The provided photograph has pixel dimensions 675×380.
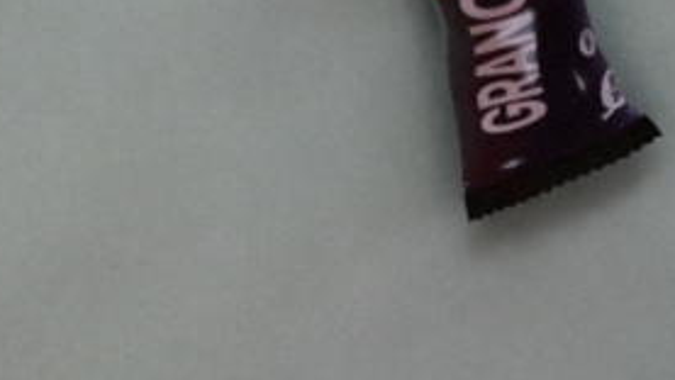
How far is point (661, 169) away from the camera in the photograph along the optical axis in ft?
1.250

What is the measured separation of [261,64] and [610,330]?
0.390 ft

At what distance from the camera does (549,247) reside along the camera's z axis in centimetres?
38.9

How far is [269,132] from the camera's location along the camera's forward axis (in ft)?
1.236

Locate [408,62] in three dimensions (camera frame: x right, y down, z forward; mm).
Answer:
(18, -32, 369)

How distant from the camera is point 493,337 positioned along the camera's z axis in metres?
0.400

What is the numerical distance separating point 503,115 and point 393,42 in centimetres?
3.5

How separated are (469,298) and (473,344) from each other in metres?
0.014

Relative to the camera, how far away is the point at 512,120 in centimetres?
35.4

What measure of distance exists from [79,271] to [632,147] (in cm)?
14.7

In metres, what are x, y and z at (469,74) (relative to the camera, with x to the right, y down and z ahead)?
(0.031, -0.028, 0.352)

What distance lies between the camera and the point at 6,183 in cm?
38.2

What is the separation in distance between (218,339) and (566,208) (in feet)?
0.326

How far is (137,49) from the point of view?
14.48 inches

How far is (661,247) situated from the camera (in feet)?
1.278

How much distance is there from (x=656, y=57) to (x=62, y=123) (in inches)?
5.94

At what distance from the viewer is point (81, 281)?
393 millimetres

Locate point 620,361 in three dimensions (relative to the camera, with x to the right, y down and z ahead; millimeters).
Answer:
(76, 46, 403)
